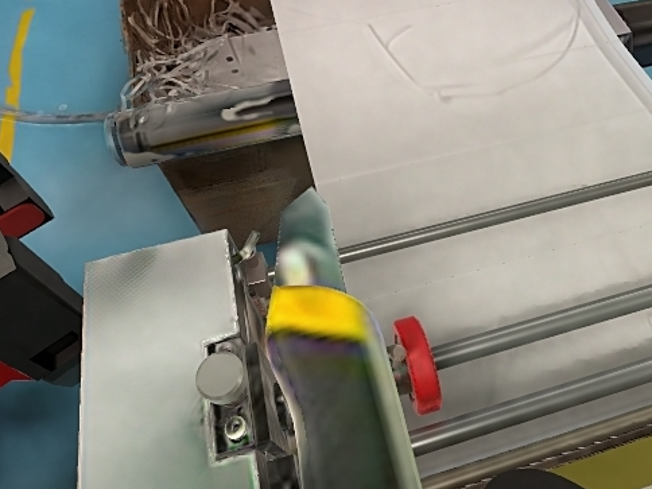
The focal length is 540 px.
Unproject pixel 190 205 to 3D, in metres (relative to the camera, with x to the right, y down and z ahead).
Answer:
(-0.239, -0.078, 1.006)

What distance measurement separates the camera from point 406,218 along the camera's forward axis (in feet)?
1.203

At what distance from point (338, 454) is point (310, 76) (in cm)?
34.4

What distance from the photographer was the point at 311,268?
18.1 centimetres

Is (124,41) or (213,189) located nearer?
(124,41)

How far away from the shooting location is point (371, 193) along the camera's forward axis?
37.8cm

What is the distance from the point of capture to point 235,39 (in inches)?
41.29

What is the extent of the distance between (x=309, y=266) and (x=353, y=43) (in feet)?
1.050

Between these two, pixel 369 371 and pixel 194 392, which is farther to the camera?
pixel 194 392

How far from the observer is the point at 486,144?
386 mm

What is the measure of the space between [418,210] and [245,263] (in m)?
0.127

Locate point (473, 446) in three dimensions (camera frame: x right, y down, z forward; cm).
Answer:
(8.2, 10.6, 30.5)

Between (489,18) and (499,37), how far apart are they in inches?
0.96

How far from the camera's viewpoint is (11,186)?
0.406 m

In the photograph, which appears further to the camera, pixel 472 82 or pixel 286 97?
pixel 286 97

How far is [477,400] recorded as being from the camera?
0.314 m

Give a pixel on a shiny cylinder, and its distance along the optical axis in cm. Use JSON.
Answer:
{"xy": [170, 123], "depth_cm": 68.9}

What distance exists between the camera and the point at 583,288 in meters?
0.333
